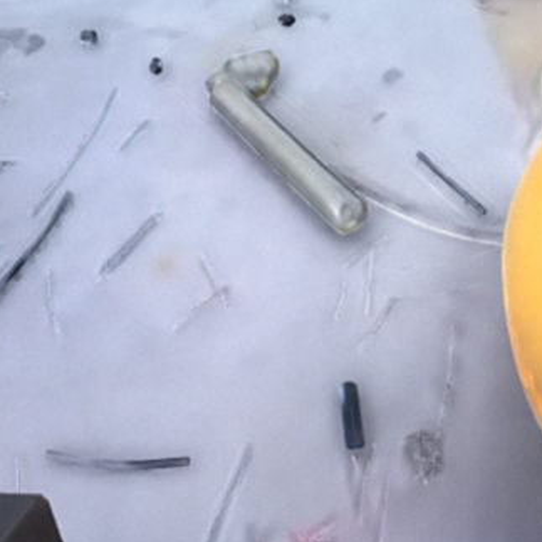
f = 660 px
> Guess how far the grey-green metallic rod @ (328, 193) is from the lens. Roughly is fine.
0.31 m
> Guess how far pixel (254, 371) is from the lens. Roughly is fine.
0.29 m
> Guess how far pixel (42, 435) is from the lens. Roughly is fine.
0.29 m
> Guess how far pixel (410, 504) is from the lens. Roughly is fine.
0.26 m
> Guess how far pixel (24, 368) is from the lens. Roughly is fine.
0.31 m
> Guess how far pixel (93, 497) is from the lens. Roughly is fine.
0.28 m
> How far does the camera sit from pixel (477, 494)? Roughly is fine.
0.26 m
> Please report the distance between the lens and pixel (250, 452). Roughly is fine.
0.28 m
